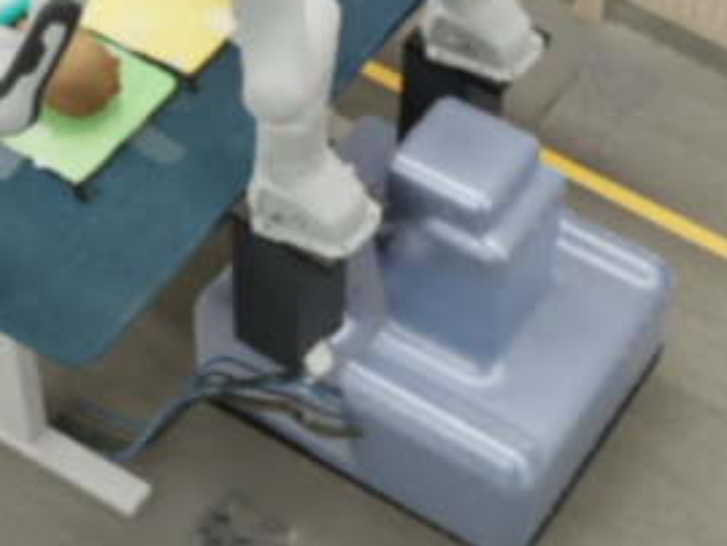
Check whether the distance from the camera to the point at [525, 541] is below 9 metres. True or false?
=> True.
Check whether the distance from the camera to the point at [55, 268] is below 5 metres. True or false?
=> True.
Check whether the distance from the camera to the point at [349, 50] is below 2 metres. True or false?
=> False.
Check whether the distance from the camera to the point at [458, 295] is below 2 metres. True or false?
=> False.
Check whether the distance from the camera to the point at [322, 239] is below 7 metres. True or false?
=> True.
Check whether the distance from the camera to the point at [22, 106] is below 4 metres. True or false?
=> True.
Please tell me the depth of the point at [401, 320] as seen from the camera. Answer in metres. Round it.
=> Around 3.5 metres.
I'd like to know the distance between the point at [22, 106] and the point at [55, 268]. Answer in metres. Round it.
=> Around 0.4 metres.
